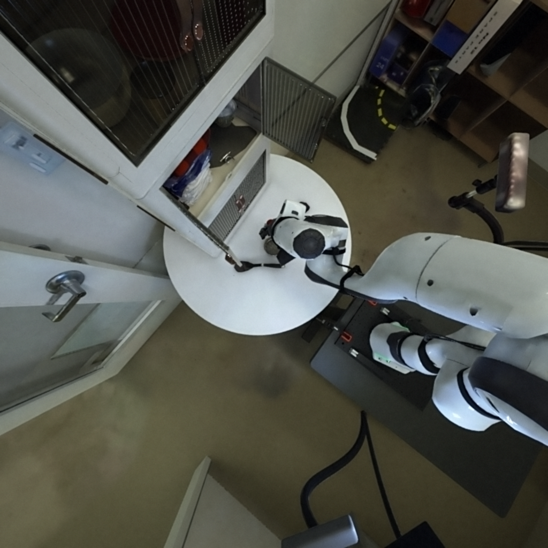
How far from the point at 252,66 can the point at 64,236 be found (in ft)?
2.54

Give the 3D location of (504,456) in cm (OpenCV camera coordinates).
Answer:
(99.4, 78.6, 79.2)

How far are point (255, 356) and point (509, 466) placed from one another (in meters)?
1.38

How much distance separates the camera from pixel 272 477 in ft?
4.65

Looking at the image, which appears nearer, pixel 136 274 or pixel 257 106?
pixel 257 106

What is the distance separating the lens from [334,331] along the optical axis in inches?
32.72

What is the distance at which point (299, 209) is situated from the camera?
0.52m

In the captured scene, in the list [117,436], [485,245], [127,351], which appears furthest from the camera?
[117,436]

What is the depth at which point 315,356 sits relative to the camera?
32.16 inches

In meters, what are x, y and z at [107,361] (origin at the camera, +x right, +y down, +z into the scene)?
(-1.111, 0.583, 1.224)

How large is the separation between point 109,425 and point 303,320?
1.78 metres

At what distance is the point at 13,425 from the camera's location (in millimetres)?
835

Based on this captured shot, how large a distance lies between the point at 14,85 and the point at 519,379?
572 millimetres

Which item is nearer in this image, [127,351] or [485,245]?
[485,245]

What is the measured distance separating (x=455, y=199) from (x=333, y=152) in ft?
5.20

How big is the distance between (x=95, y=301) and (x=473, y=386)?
1107 mm

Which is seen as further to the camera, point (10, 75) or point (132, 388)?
point (132, 388)

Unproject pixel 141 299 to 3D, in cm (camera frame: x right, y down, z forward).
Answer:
(-73.5, 14.1, 102.0)

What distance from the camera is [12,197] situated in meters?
0.47

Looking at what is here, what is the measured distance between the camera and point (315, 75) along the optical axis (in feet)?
3.85

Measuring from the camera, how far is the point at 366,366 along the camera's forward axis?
2.644 feet

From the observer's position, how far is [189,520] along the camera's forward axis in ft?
3.36

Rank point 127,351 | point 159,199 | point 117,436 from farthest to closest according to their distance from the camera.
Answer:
point 117,436
point 127,351
point 159,199
